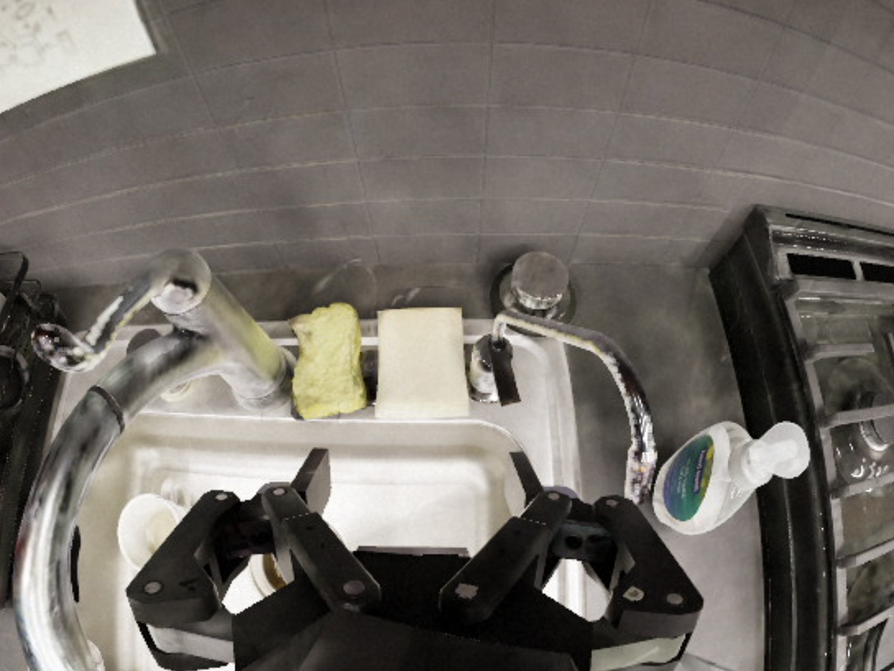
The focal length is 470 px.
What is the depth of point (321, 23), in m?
0.227
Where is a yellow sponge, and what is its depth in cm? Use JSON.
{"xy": [317, 370], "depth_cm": 39.3}
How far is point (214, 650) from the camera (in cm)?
8.7
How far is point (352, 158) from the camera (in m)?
0.332
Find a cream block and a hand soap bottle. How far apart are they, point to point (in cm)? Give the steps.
Cream block: pixel (434, 385), depth ≈ 37.3 cm
Hand soap bottle: pixel (697, 476), depth ≈ 28.7 cm
Difference across the image ≈ 19.8 cm
Depth difference = 37.3 - 28.7 = 8.6 cm
Straight-line distance = √(difference across the image² + depth difference²) = √(19.8² + 8.6²) = 21.6 cm
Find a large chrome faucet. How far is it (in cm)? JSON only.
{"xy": [48, 625], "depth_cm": 14.8}
